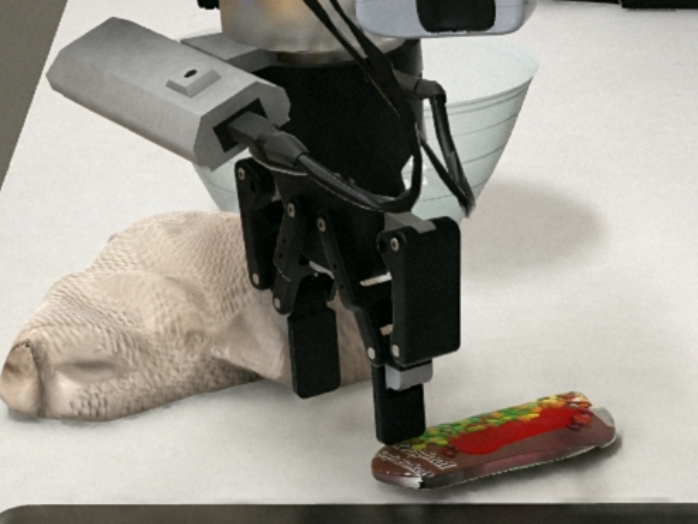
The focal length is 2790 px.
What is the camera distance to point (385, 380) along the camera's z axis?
1159 millimetres

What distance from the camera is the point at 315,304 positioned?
3.996ft

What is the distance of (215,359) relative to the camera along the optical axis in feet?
4.147

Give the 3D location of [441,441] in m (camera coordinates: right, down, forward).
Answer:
(0.039, 0.076, 1.178)

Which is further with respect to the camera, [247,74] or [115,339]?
[115,339]

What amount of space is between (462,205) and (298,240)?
0.195m

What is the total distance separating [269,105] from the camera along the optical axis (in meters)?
1.056

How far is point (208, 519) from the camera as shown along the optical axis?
1.123 m

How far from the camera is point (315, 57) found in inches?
43.97

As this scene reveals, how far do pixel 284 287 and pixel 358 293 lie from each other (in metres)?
0.066

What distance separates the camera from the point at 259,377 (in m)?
1.282

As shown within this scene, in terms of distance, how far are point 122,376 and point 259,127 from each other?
0.779ft

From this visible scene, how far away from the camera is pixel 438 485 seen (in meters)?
1.148

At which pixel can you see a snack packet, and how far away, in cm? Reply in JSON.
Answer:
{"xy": [438, 456], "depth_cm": 115.9}

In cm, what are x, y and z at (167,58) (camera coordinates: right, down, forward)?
(-7.1, -8.0, 109.6)

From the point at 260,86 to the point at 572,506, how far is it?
0.737 ft
